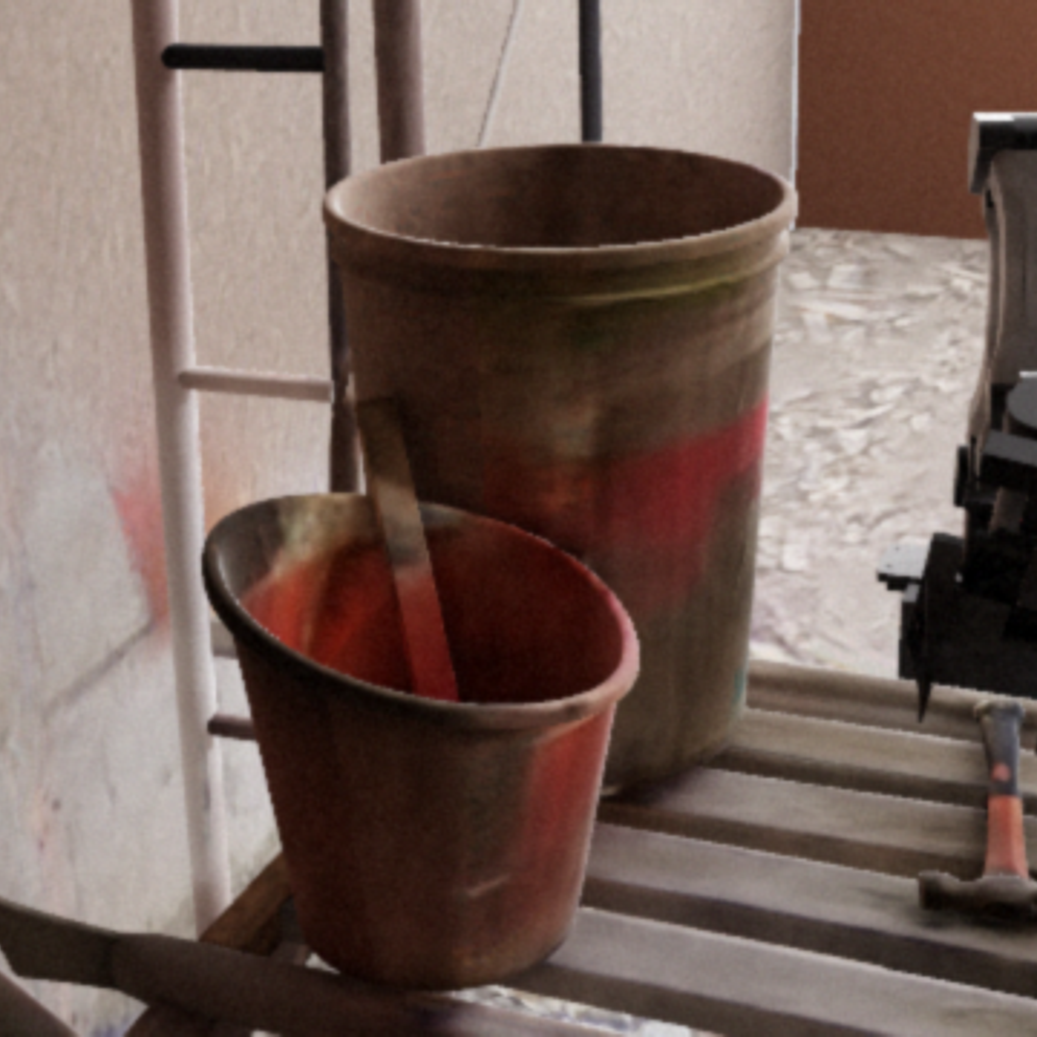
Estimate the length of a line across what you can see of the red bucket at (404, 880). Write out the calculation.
True size: about 21.9 cm
Edge pixels: (265, 774), (638, 668)
Apparent size = sqrt((638 - 265)^2 + (774 - 668)^2) = 388 px
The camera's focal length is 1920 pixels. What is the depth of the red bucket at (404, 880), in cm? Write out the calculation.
Depth = focal length * true size / apparent size = 1920 * 21.9 / 388 = 108.4 cm
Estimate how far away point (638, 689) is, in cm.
130.1
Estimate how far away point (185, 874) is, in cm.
266.4
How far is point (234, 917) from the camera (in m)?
1.199
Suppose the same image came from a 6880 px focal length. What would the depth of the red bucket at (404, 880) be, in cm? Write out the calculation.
Depth = focal length * true size / apparent size = 6880 * 21.9 / 388 = 388.3 cm
